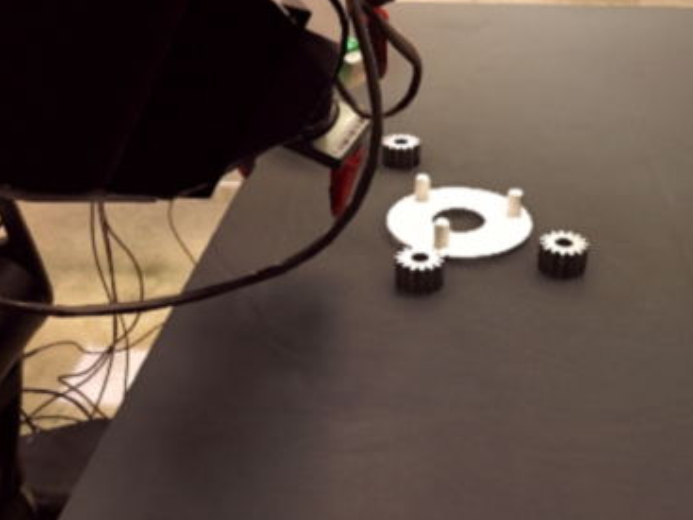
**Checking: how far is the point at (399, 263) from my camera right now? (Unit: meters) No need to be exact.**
0.72 m

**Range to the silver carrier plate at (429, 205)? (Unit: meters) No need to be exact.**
0.84 m

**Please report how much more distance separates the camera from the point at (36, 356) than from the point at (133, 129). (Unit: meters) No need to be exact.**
1.89 m

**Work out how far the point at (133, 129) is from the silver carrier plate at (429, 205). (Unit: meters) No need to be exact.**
0.60 m

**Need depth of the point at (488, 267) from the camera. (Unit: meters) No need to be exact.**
0.76 m

